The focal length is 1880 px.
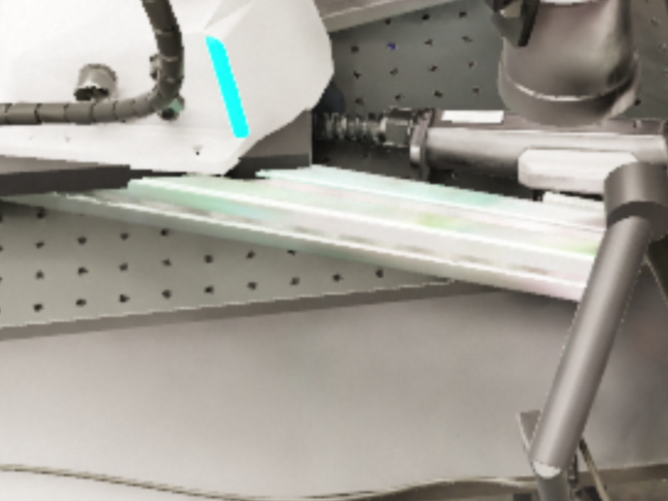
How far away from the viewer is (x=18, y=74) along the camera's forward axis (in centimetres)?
112.5

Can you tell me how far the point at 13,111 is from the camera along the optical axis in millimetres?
1119

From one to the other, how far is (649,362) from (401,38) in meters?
0.312

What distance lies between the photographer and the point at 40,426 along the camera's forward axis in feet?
3.560

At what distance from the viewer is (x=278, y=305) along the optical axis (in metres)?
1.125

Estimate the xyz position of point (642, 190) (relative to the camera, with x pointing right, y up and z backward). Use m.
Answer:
(0.141, 0.028, -0.857)

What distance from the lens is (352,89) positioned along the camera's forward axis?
1.241 metres

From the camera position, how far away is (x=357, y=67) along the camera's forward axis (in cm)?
125.6

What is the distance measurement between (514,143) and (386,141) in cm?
8.3

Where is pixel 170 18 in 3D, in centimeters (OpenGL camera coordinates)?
(-8.1, 11.6, -96.1)

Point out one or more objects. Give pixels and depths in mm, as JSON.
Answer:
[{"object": "dark grey tapered container", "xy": [590, 77], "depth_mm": 938}]

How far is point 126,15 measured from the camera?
1.088 metres

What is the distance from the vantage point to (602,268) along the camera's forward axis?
0.866 m

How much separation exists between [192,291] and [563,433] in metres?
0.329

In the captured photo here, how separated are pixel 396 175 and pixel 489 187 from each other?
60mm
